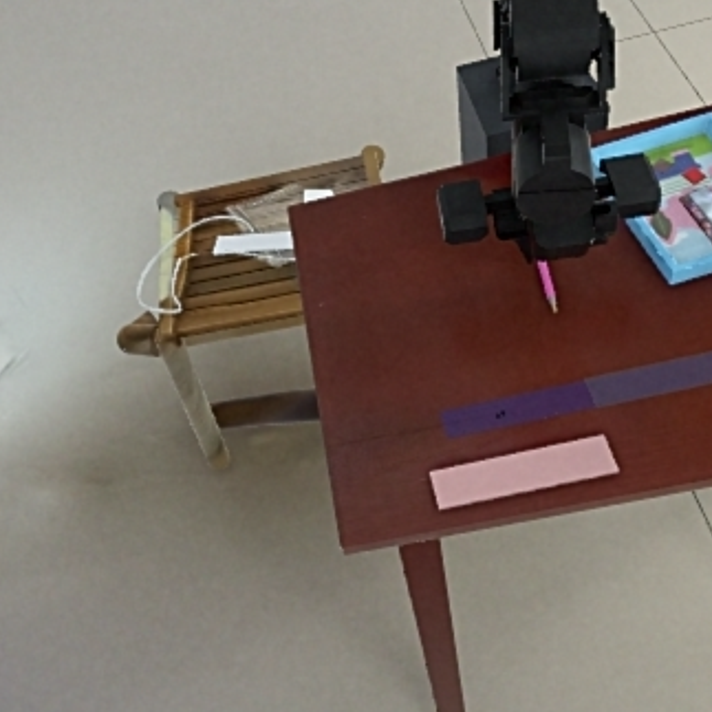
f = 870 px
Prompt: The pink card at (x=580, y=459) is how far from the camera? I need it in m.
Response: 0.766

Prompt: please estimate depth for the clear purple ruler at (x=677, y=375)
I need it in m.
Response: 0.801

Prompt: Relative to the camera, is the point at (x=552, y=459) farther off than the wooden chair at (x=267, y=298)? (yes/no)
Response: No.

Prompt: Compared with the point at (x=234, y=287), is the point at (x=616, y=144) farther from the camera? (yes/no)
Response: No.

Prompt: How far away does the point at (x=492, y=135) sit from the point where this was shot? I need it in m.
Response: 1.022

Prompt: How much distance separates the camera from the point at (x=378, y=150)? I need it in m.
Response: 1.556

